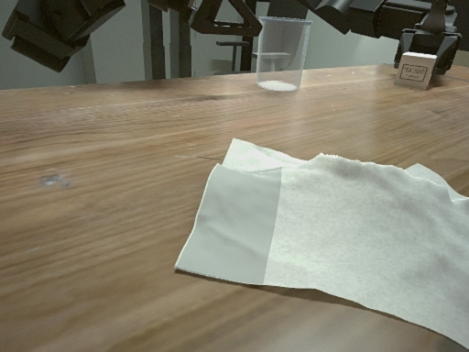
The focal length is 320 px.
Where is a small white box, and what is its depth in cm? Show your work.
Pixel: (417, 71)
Endpoints: (410, 87), (420, 53)
Apparent size = sqrt((420 - 410)**2 + (87 - 53)**2) = 35 px
Real size ~ 6.3 cm
Depth = focal length * real size / apparent size = 320 * 6.3 / 35 = 57.6 cm
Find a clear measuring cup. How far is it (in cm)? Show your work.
Pixel: (285, 64)
Endpoints: (281, 90), (286, 18)
Apparent size = sqrt((286 - 281)**2 + (90 - 18)**2) = 72 px
Real size ~ 9.4 cm
Depth = focal length * real size / apparent size = 320 * 9.4 / 72 = 41.8 cm
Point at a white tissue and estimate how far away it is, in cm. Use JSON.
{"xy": [244, 237], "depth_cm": 17.3}
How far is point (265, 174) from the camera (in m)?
0.216
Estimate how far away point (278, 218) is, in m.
0.187
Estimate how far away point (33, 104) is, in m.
0.355
